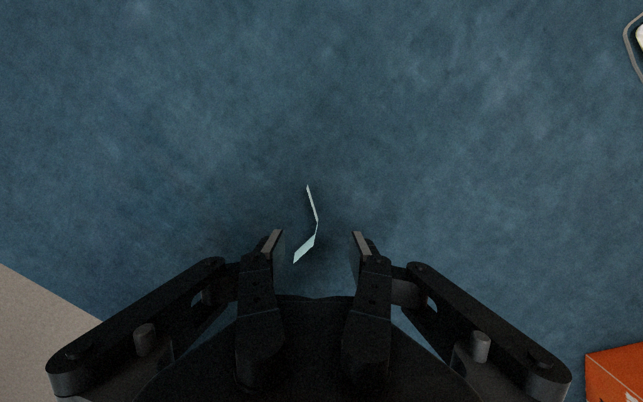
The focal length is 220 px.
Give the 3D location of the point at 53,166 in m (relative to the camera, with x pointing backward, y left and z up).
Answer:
(-0.187, 0.231, 0.029)

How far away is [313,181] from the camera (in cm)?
19.1

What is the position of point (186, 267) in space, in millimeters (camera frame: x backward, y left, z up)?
(-212, 131, -64)

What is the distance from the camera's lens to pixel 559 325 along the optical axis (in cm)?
23.1

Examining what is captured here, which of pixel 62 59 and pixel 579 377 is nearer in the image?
pixel 62 59

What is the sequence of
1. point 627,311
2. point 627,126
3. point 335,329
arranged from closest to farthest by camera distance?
point 335,329 < point 627,126 < point 627,311

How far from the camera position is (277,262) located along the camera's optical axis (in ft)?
0.425

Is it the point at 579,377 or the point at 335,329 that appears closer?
the point at 335,329

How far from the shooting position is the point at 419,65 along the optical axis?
16.8 cm

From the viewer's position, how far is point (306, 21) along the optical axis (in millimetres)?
161

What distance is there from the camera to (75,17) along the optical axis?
16.0 centimetres

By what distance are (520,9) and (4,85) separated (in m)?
0.399

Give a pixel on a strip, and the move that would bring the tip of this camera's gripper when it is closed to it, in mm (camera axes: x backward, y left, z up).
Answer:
[309,243], offset (-44, 7, -7)

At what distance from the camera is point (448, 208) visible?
0.197m

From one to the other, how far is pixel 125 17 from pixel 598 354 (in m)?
0.542

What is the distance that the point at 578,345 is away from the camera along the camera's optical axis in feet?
0.779

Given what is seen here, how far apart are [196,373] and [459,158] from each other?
0.215 meters

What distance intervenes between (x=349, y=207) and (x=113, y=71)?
0.710 ft
